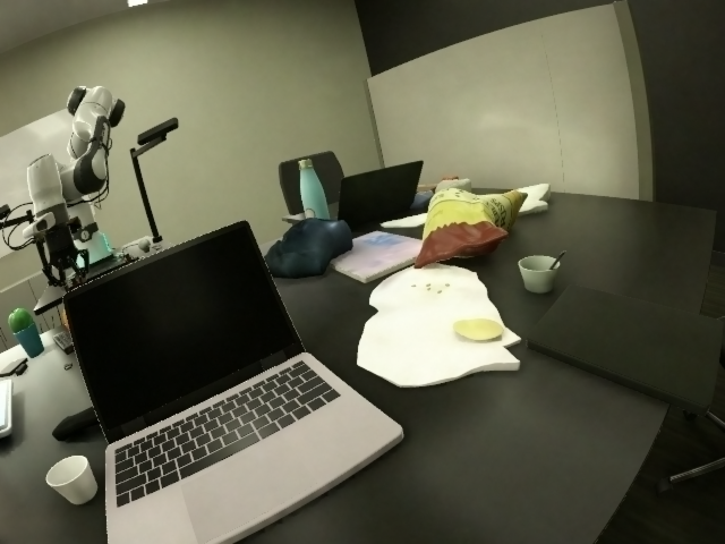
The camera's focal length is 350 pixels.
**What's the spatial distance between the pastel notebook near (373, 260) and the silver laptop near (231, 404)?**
18.3 inches

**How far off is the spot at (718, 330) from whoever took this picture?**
10.5 inches

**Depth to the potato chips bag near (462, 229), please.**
25.4 inches

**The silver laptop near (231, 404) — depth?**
15.1 inches

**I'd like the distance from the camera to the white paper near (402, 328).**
19.6 inches

